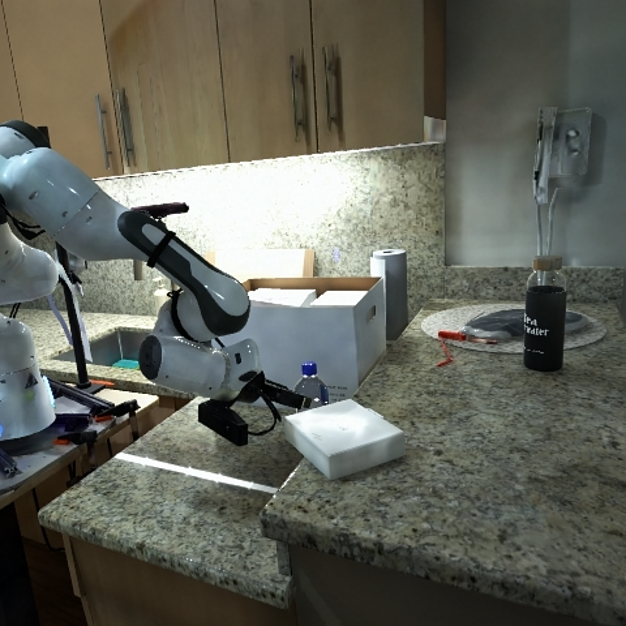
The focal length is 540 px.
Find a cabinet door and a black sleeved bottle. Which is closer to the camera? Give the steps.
Cabinet door: at (350, 84), depth ≈ 138.6 cm
Black sleeved bottle: at (537, 359), depth ≈ 107.7 cm
Comparison: 107.7 < 138.6
Answer: black sleeved bottle
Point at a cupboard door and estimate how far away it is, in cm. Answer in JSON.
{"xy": [166, 134], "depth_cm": 170.2}
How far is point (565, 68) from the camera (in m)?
1.423
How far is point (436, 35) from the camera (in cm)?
141.6
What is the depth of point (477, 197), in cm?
160.7
